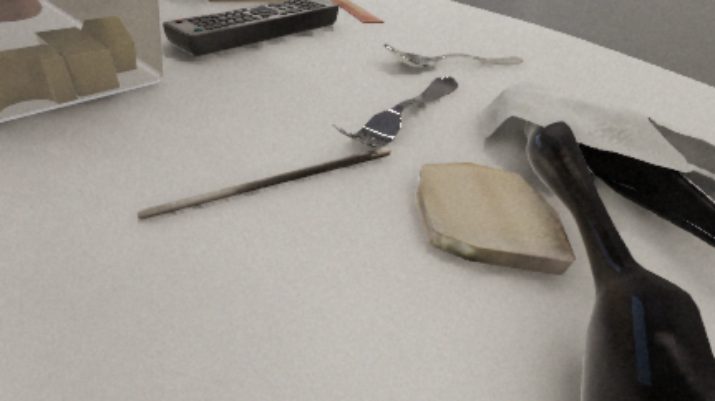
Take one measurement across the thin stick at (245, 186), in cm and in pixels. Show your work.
Physical size ≈ 14.7 cm
Edges: (137, 215), (389, 150)
Size in pixels = √((389 − 137)² + (215 − 150)²) = 260 px
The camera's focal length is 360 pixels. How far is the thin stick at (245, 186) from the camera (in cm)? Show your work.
Depth = focal length × physical size / size in pixels = 360 × 14.7 / 260 = 20.4 cm
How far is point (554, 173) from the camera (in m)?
0.185
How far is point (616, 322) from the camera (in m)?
0.108
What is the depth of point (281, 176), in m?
0.197
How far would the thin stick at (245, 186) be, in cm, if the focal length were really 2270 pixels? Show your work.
Depth = focal length × physical size / size in pixels = 2270 × 14.7 / 260 = 128.3 cm
